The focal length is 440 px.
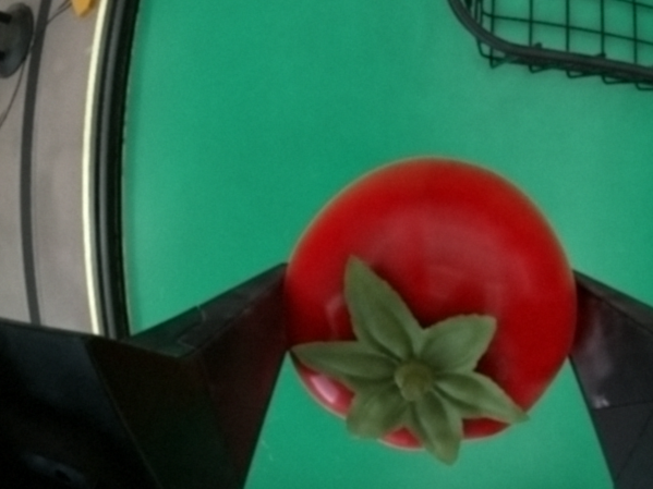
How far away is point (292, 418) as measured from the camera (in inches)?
12.39

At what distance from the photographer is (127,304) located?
0.333m

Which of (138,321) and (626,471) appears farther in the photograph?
(138,321)

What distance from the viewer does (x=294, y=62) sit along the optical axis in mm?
268

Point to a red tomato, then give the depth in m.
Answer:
(440,257), 0.073 m

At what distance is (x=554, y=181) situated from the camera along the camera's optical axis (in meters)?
0.246

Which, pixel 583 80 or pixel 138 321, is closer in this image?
pixel 583 80

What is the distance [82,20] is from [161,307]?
1269 millimetres

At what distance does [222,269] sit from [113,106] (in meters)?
0.146

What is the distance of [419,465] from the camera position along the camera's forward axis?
30.1 cm

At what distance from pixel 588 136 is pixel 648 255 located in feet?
0.307

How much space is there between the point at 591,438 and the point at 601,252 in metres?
0.150

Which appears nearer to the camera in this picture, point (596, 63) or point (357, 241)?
point (357, 241)

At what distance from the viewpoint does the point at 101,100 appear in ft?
0.959

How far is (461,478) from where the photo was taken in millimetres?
297

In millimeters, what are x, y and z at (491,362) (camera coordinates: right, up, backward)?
(30, -22, -74)

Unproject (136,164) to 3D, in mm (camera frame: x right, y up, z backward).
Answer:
(-143, 57, -305)

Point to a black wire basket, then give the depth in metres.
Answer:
[650,77], 0.120 metres

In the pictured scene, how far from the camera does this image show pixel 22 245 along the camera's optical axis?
1304 mm
